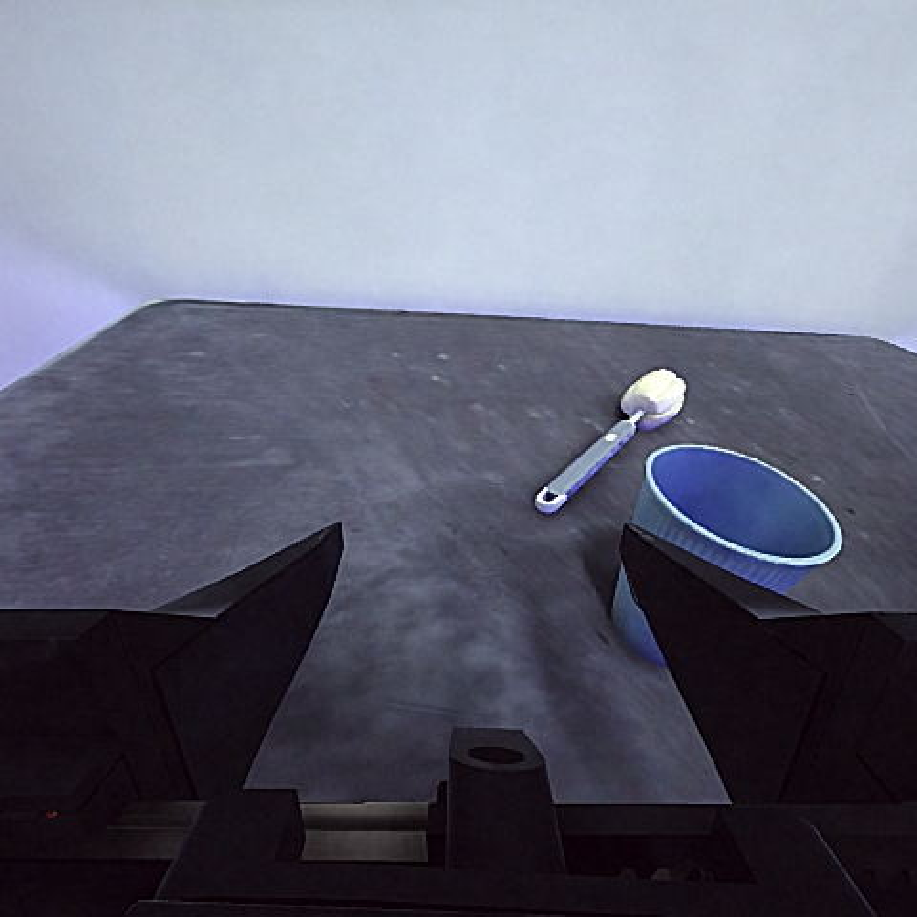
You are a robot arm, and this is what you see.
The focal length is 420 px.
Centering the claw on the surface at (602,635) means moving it 7.5 centimeters right and 11.3 centimeters down.
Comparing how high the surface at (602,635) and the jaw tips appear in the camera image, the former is lower.
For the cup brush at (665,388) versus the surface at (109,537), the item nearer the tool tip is the surface at (109,537).
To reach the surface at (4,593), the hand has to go left.
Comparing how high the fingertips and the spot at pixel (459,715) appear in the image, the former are higher.
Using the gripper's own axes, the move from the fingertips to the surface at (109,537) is 23.4 centimeters left, 7.0 centimeters down and 11.9 centimeters forward.
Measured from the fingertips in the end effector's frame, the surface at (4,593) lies 26.0 centimeters left, 7.9 centimeters down and 7.6 centimeters forward.
